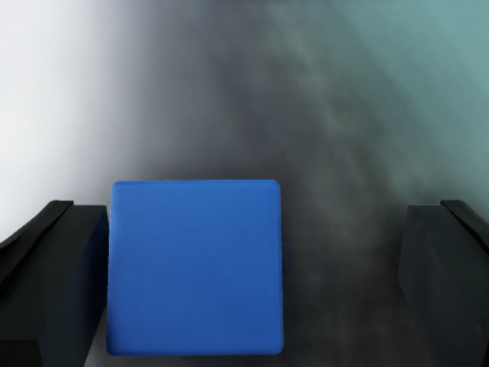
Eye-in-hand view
Question: Point (444, 70) relative to the end effector axis, up/down, as seen from the wrist camera (cm)?
Answer: Roughly 3.1 cm up.

Question: aligned with point (463, 68) within 3 cm? Reply YES or NO.
Answer: NO

Question: Find the gripper displacement, left-right and up-down in the camera view, that aligns it with point (382, 179). (in cm)
Answer: 3.4 cm to the right and 0.6 cm up, then it's aligned.

Question: Is point (444, 70) still farther away than 5.2 cm along the line the tool tip is pointing? Reply YES or NO.
Answer: NO

